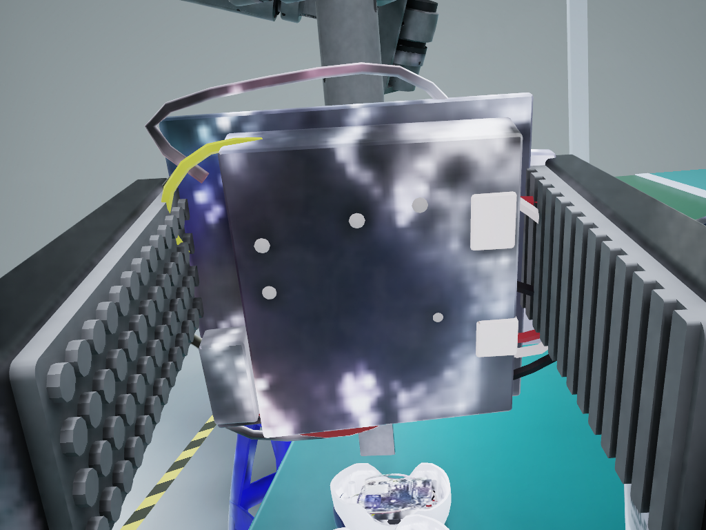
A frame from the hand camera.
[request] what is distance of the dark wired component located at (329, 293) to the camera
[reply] around 9.9 centimeters
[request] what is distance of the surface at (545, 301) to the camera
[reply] around 9.5 centimeters
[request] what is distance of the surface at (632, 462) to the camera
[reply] around 6.9 centimeters
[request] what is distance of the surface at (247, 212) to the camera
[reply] around 9.4 centimeters
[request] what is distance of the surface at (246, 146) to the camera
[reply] around 9.3 centimeters
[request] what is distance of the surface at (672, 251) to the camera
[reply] around 6.5 centimeters
